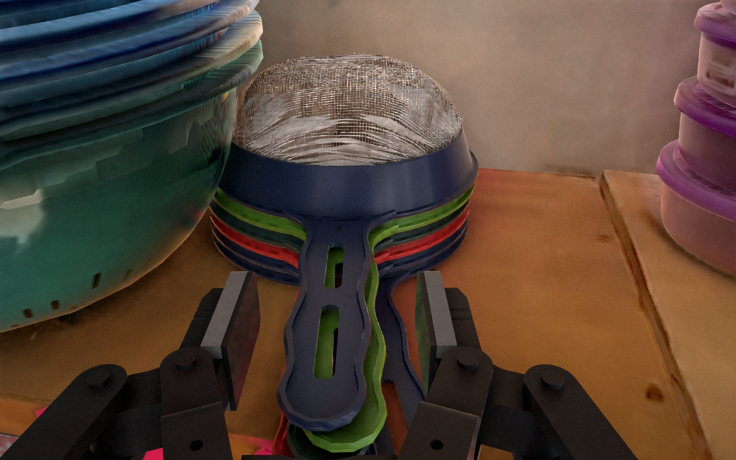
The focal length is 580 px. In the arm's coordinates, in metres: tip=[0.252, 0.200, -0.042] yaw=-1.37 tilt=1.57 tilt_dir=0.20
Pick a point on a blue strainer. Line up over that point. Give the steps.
Blue strainer: pixel (302, 199)
Going straight down, the gripper lands at: (337, 350)
Error right in the image: about -0.021 m
Error up in the image: about 0.096 m
Image right, in the arm's axes = (cos(yaw), sin(yaw)) = (cos(-1.37), sin(-1.37)) = (0.199, -0.980)
Image up, in the arm's axes = (-sin(yaw), cos(yaw)) = (0.980, 0.199)
Move = error right * image right + error up * image up = -0.021 * (0.199, -0.980) + 0.096 * (0.980, 0.199) = (0.090, 0.040) m
Target = tip + move = (0.252, 0.200) + (0.090, 0.040) = (0.342, 0.240) m
Distance to move = sqrt(0.090^2 + 0.040^2) = 0.098 m
Lined up before the move (within 0.02 m)? 0.098 >= 0.02, so no
